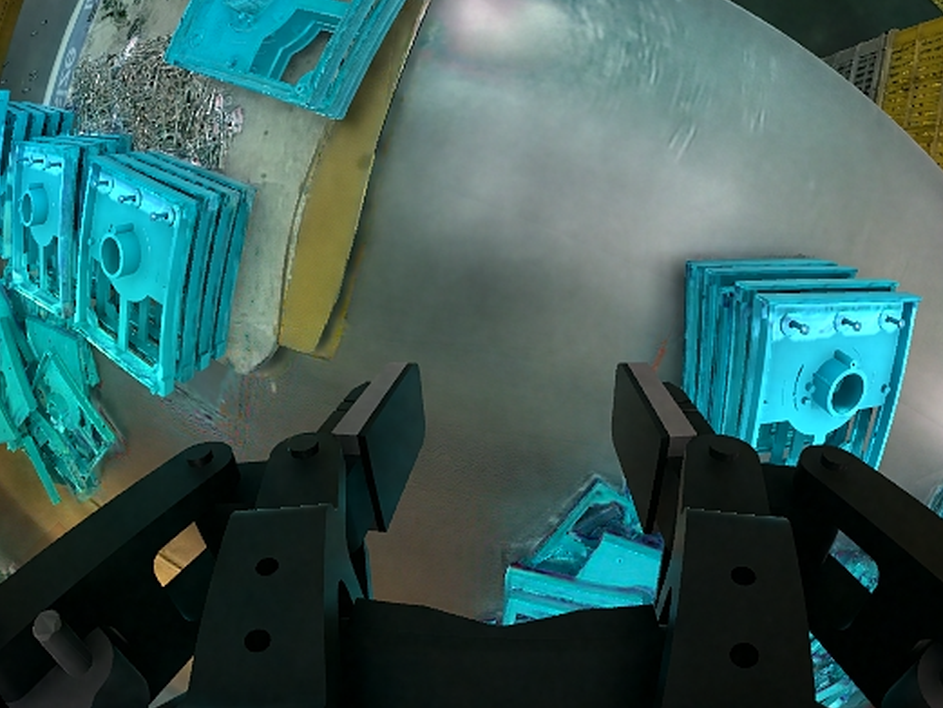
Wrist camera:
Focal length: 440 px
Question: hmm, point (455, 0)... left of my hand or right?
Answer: left

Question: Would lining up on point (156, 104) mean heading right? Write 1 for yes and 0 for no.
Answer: 0

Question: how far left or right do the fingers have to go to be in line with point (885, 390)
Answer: Approximately 18.7 centimeters to the right.

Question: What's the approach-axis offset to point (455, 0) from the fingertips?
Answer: Estimated 15.9 centimeters.

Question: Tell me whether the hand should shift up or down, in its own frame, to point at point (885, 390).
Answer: You'd move down.

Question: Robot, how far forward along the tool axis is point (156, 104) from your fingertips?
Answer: Roughly 12.9 centimeters ahead of the tips.

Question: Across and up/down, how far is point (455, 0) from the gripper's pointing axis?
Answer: The gripper should go 4.0 centimeters to the left and 17.1 centimeters up.

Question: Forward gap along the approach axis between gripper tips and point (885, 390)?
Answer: Point (885, 390) is 6.3 centimeters ahead.

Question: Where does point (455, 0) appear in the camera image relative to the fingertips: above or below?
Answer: In the camera image, point (455, 0) is above the fingertips.

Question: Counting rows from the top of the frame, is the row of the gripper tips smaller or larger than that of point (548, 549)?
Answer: The row number is smaller for the gripper tips.

